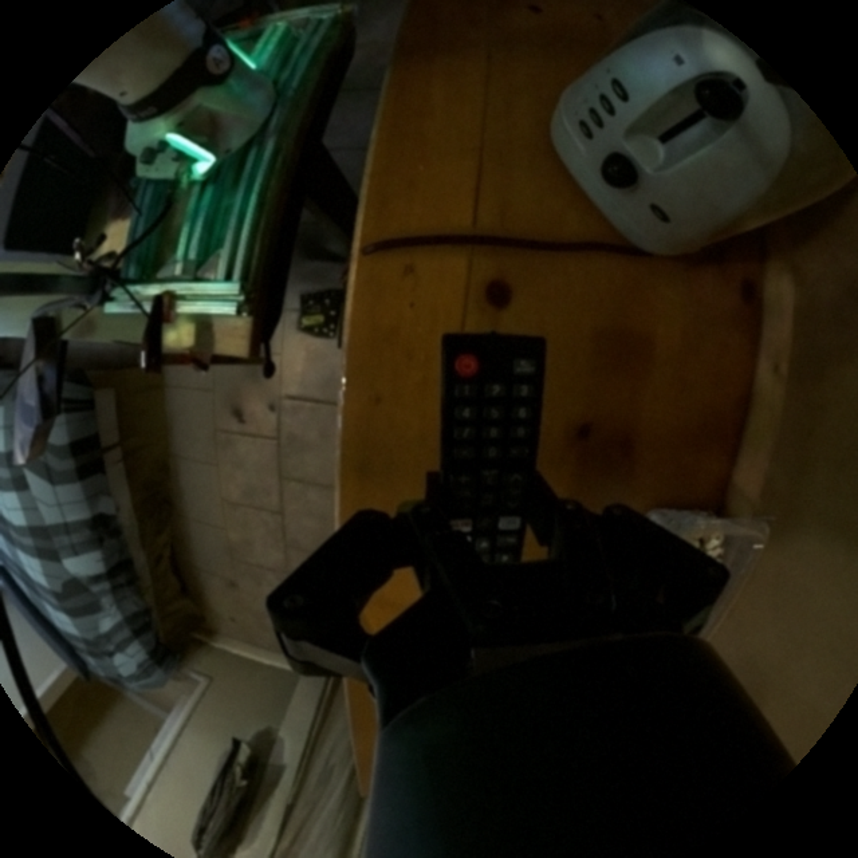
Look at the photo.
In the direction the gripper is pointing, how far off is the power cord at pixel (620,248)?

7.7 cm

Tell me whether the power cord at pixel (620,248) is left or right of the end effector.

Right

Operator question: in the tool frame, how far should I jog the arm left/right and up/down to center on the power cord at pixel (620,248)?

Right by 11.7 cm, up by 15.2 cm

